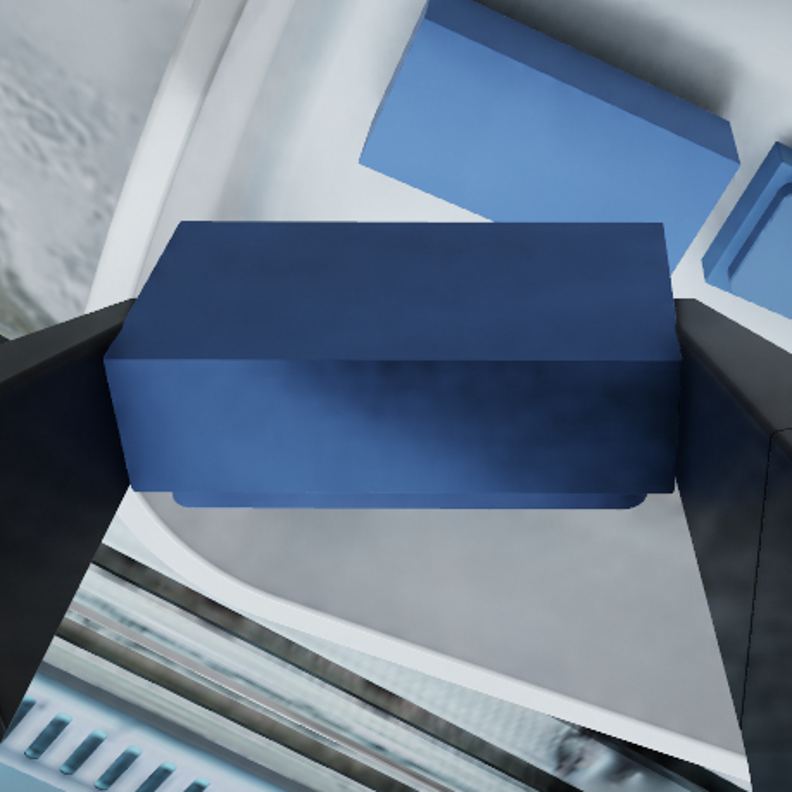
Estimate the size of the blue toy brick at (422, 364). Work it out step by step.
Real size ≈ 6.4 cm
Opposite edges: (105, 364), (681, 364)
Size in pixels = 681 − 105 = 576 px
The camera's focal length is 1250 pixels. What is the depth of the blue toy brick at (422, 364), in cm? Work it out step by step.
Depth = focal length × real size / size in pixels = 1250 × 6.4 / 576 = 13.9 cm
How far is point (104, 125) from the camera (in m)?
0.258
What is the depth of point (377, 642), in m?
0.236
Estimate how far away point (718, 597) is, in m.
0.129
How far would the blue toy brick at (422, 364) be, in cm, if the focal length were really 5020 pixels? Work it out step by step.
Depth = focal length × real size / size in pixels = 5020 × 6.4 / 576 = 55.8 cm
